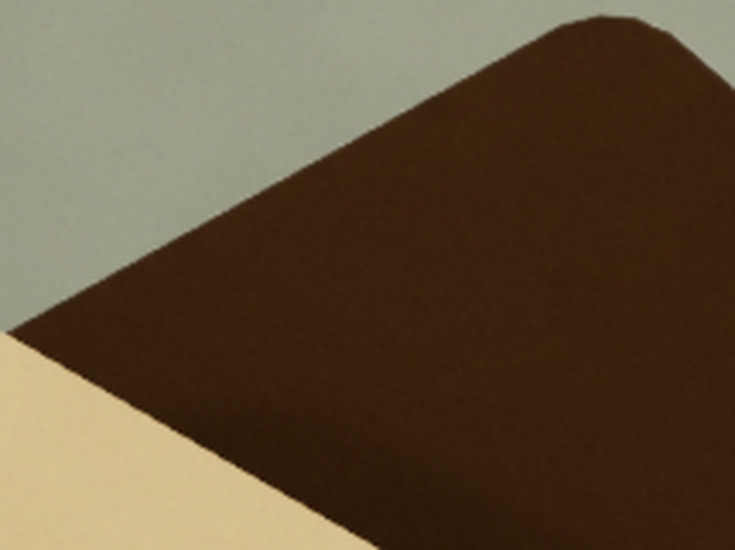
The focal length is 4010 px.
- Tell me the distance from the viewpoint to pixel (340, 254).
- About 52.8 centimetres
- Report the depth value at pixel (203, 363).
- About 51.6 centimetres
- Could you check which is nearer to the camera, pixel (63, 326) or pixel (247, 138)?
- Pixel (63, 326)
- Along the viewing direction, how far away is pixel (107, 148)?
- About 164.5 centimetres
